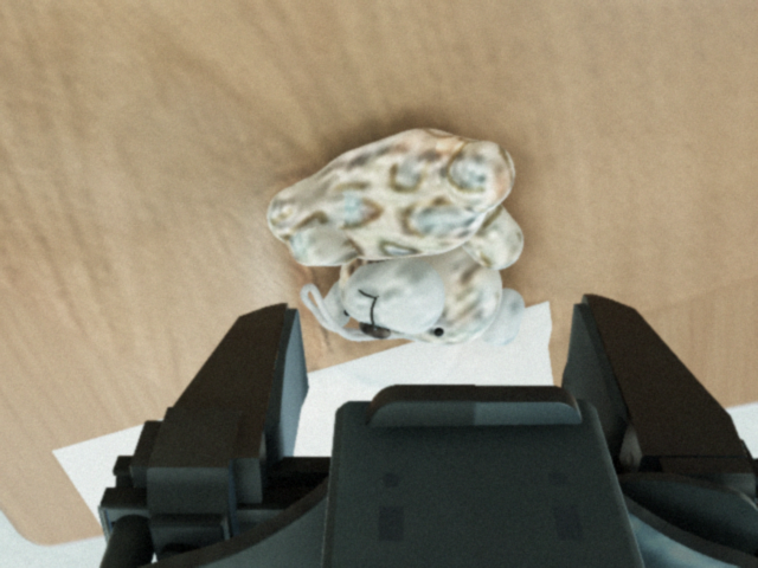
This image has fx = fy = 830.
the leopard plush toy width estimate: 6.1 cm
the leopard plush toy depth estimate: 20.5 cm
